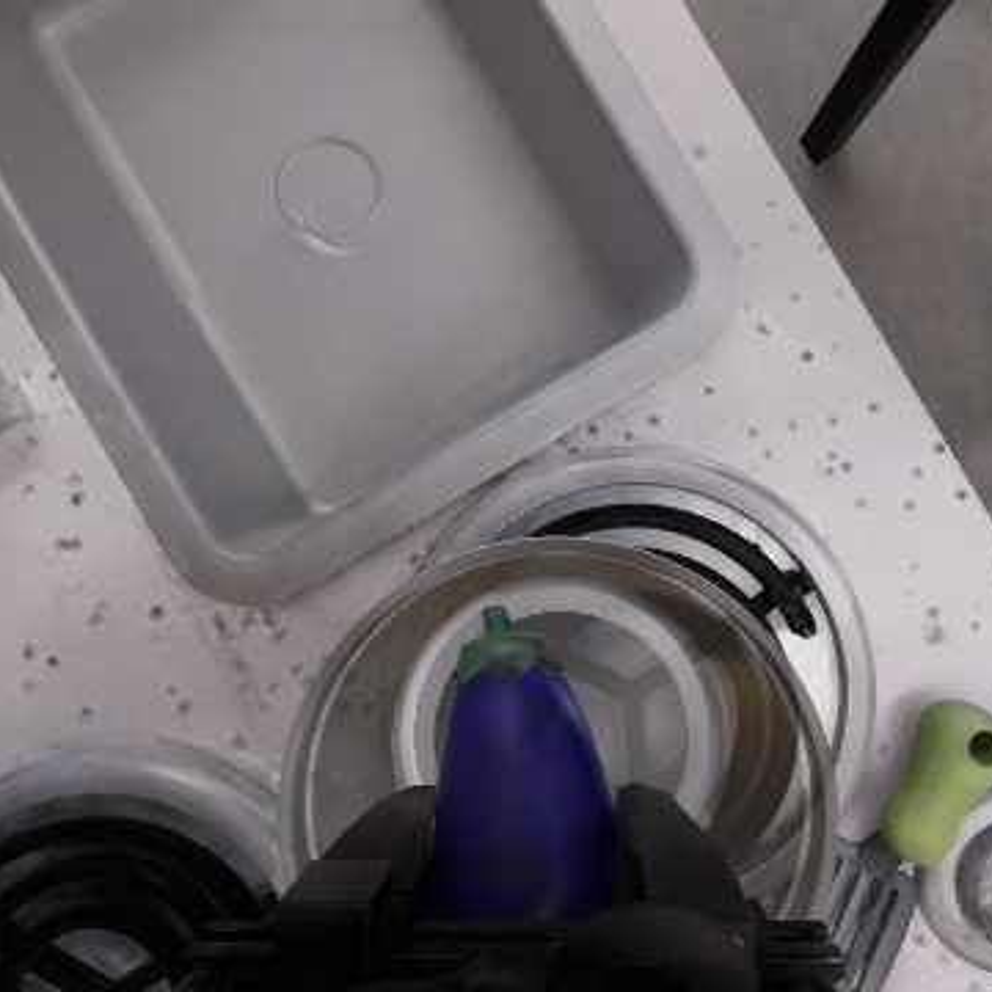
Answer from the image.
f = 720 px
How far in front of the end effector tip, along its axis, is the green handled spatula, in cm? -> 3.4 cm
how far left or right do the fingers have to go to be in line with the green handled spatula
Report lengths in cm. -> 10.4 cm right
